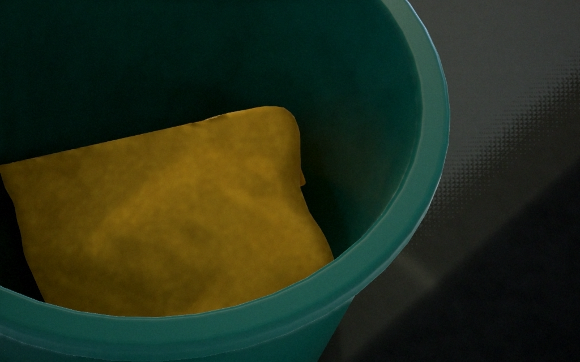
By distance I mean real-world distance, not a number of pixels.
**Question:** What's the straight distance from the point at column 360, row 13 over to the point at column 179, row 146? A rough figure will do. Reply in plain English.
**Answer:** The 3D distance between the point at column 360, row 13 and the point at column 179, row 146 comes to 7 centimeters.

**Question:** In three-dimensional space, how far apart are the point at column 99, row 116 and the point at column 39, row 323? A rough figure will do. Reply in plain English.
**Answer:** distance from the point at column 99, row 116 to the point at column 39, row 323 is roughly 16 centimeters

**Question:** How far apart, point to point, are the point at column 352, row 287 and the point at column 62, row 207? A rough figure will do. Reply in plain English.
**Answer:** Between the point at column 352, row 287 and the point at column 62, row 207, the distance is 13 centimeters.

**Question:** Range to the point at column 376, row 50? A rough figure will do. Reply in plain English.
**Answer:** In this image, the depth of the point at column 376, row 50 is roughly 38 centimeters.

